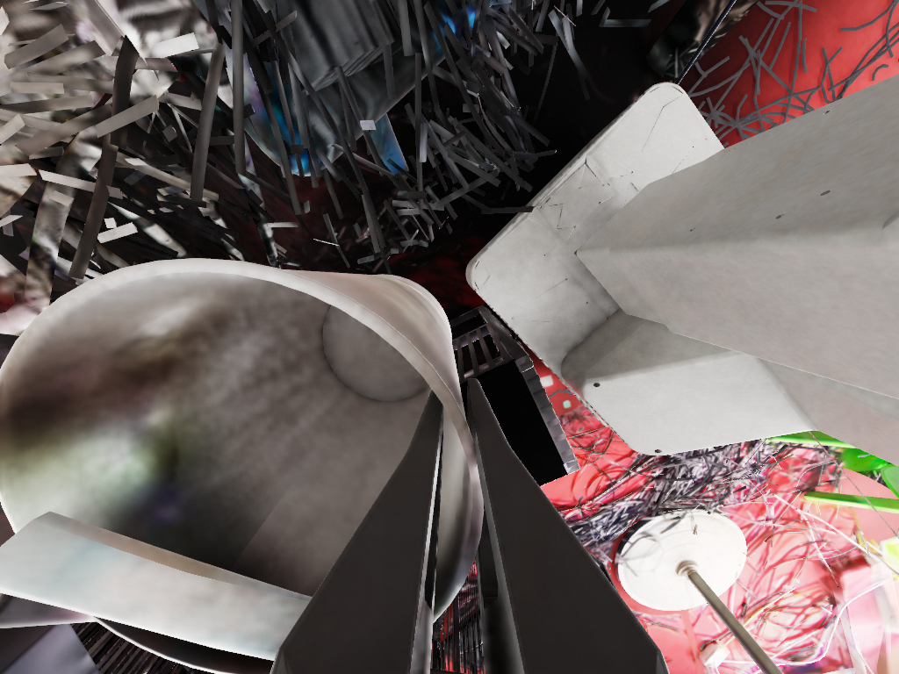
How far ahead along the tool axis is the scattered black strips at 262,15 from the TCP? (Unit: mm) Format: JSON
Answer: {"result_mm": 279}
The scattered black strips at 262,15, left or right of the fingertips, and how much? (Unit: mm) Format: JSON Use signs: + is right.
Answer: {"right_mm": -149}
